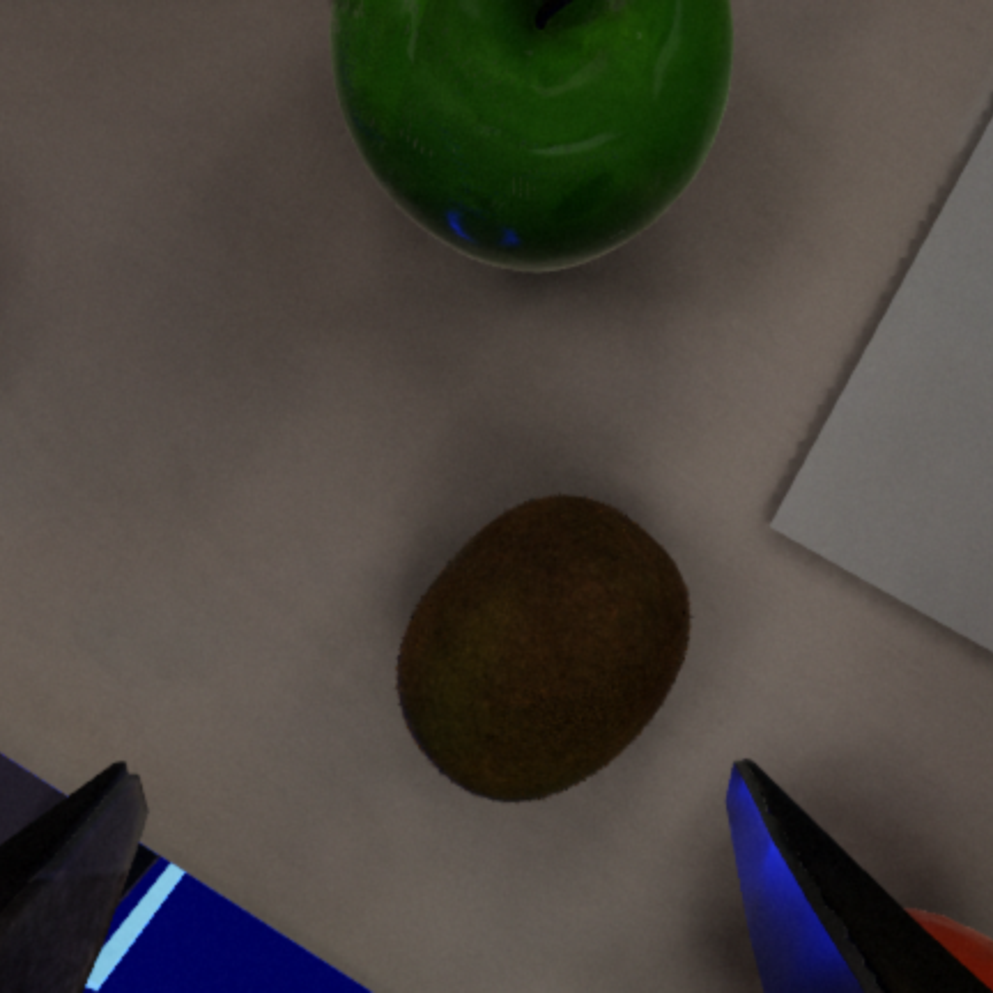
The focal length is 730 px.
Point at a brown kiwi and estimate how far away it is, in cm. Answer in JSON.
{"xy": [486, 656], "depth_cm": 14.7}
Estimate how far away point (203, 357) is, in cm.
19.0
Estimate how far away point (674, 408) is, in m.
0.199
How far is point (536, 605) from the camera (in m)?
0.147
